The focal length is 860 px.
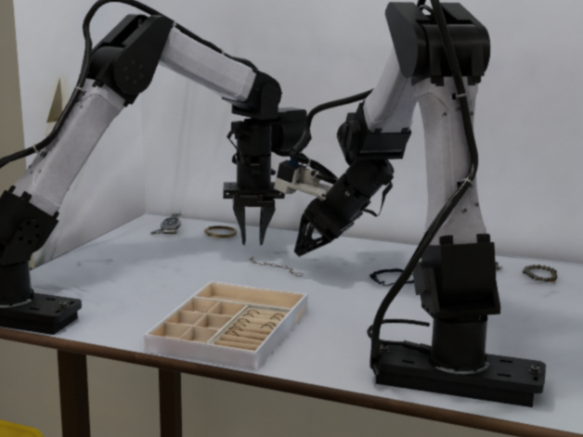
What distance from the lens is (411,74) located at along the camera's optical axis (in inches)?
39.56

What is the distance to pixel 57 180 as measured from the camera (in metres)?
1.176

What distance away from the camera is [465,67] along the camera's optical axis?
1.007 m

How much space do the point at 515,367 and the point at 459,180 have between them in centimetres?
23.0

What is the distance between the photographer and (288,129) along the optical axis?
142.2 centimetres

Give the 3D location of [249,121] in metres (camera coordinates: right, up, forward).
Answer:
(-0.069, 0.158, 1.394)

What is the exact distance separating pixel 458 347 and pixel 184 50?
592 millimetres

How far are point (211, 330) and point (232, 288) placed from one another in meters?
0.164

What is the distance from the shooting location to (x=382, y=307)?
99.3cm

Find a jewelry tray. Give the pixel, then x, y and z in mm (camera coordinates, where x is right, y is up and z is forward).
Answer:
(224, 307), at (-95, -126, 1215)

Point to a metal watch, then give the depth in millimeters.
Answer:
(165, 227), 1611 millimeters

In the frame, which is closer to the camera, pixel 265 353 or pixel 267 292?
pixel 265 353

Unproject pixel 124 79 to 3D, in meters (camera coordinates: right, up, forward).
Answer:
(-0.232, 0.194, 1.188)

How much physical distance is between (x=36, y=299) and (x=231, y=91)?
0.429 meters

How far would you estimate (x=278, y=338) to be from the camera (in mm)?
1127

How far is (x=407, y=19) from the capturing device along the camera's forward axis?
3.320 feet

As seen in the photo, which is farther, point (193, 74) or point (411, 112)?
point (193, 74)

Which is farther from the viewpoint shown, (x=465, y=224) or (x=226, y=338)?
(x=226, y=338)

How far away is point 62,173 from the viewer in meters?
1.180
